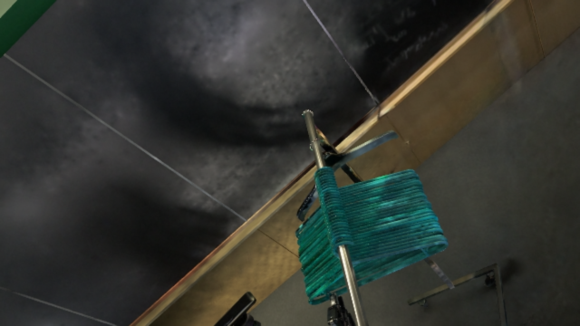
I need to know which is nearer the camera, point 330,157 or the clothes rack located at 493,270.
point 330,157
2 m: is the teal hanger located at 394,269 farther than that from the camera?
no
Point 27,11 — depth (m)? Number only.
1.62
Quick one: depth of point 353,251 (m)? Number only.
1.13
